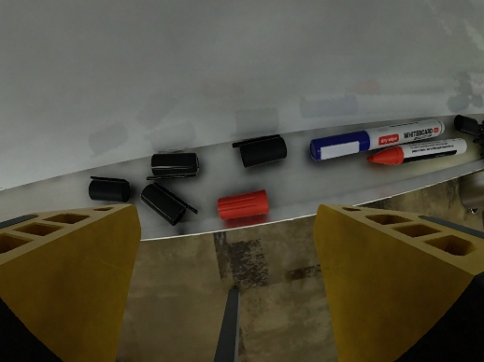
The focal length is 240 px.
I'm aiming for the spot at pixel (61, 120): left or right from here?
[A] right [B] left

B

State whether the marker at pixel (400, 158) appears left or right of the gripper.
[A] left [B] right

B

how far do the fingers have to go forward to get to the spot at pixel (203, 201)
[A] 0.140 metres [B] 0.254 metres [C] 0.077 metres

C

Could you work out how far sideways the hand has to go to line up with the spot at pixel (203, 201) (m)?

left 0.016 metres

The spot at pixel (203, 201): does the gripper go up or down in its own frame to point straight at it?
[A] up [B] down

B

